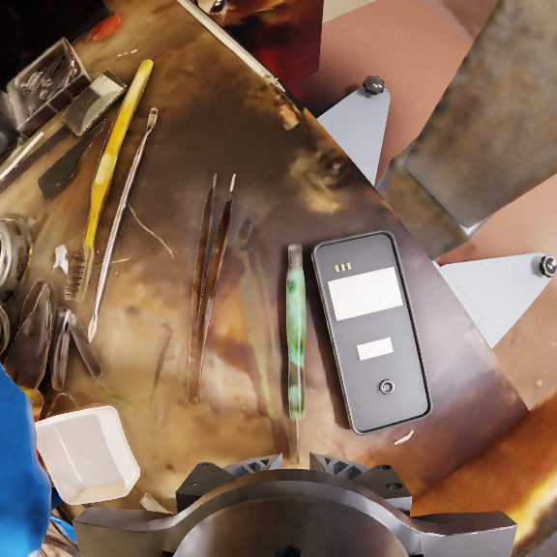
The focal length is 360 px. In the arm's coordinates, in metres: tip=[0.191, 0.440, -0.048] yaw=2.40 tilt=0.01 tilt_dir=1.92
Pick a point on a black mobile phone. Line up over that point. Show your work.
Black mobile phone: pixel (363, 337)
Spot straight below the gripper: (296, 445)
Error right in the image ≈ 0.038 m
Error up in the image ≈ 0.065 m
Image right, in the arm's axes = (cos(yaw), sin(yaw)) = (cos(2.40), sin(2.40)) = (-0.737, 0.675)
Image up, in the arm's axes = (-sin(yaw), cos(yaw)) = (-0.675, -0.737)
Move = error right × image right + error up × image up = 0.038 × (-0.737, 0.675) + 0.065 × (-0.675, -0.737) = (-0.072, -0.022) m
Target = tip + move = (0.191, 0.440) + (-0.072, -0.022) = (0.119, 0.418) m
Distance to move = √((-0.072)² + (-0.022)²) = 0.075 m
Lined up already (within 0.02 m)? 0.075 ≥ 0.02, so no
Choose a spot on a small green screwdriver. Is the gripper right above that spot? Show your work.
Small green screwdriver: pixel (292, 279)
Spot straight below the gripper: (296, 445)
Error right in the image ≈ -0.001 m
Error up in the image ≈ 0.098 m
Image right, in the arm's axes = (cos(yaw), sin(yaw)) = (cos(2.40), sin(2.40)) = (-0.737, 0.675)
Image up, in the arm's axes = (-sin(yaw), cos(yaw)) = (-0.675, -0.737)
Move = error right × image right + error up × image up = -0.001 × (-0.737, 0.675) + 0.098 × (-0.675, -0.737) = (-0.065, -0.073) m
Target = tip + move = (0.191, 0.440) + (-0.065, -0.073) = (0.126, 0.367) m
Distance to move = √((-0.065)² + (-0.073)²) = 0.098 m
Lined up (within 0.02 m)? 0.098 ≥ 0.02, so no
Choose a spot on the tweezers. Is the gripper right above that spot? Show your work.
Tweezers: pixel (202, 317)
Spot straight below the gripper: (296, 445)
Error right in the image ≈ -0.055 m
Error up in the image ≈ 0.076 m
Image right, in the arm's axes = (cos(yaw), sin(yaw)) = (cos(2.40), sin(2.40)) = (-0.737, 0.675)
Image up, in the arm's axes = (-sin(yaw), cos(yaw)) = (-0.675, -0.737)
Move = error right × image right + error up × image up = -0.055 × (-0.737, 0.675) + 0.076 × (-0.675, -0.737) = (-0.011, -0.093) m
Target = tip + move = (0.191, 0.440) + (-0.011, -0.093) = (0.180, 0.347) m
Distance to move = √((-0.011)² + (-0.093)²) = 0.094 m
Lined up (within 0.02 m)? 0.094 ≥ 0.02, so no
